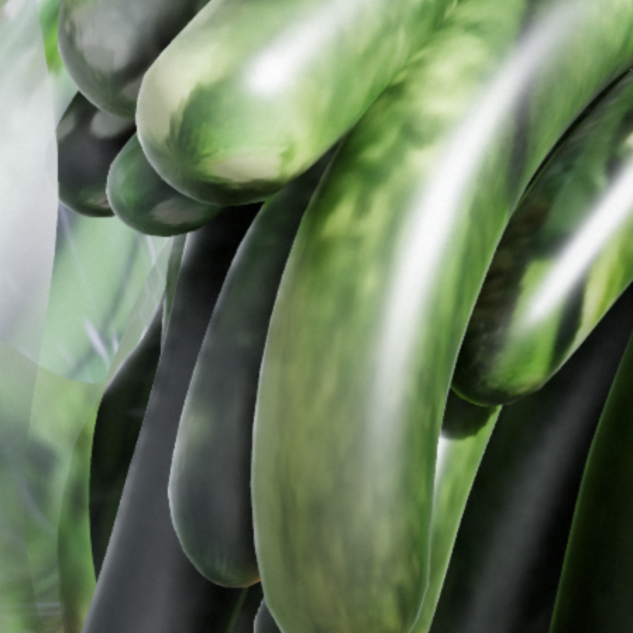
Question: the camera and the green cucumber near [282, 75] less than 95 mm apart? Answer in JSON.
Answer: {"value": false}

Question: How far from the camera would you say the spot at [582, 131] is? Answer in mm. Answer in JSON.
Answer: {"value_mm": 181}

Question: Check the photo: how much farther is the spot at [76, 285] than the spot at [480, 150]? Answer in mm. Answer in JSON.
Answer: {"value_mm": 188}

